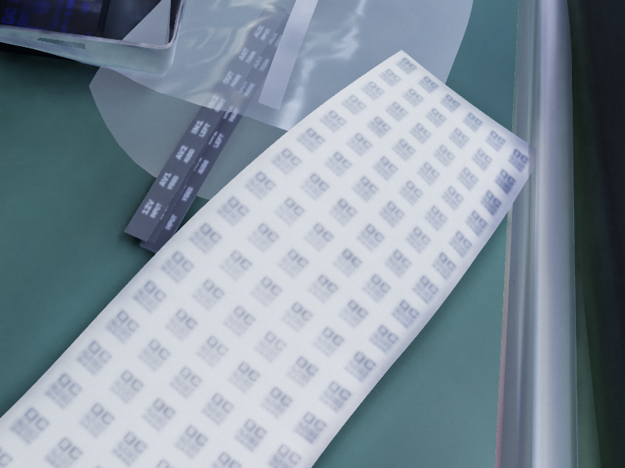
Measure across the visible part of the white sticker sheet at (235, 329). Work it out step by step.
Actual size ≈ 10.9 cm
Endpoints: (156, 253), (339, 430)
Size in pixels = √((339 - 156)² + (430 - 253)²) = 255 px
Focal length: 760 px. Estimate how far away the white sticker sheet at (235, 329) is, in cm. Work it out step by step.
Depth = focal length · actual size / size in pixels = 760 · 10.9 / 255 = 32.5 cm
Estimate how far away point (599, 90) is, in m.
0.411
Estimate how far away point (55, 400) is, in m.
0.315
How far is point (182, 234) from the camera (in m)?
0.337
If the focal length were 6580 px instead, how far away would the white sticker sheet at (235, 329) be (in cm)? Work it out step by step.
Depth = focal length · actual size / size in pixels = 6580 · 10.9 / 255 = 281.3 cm
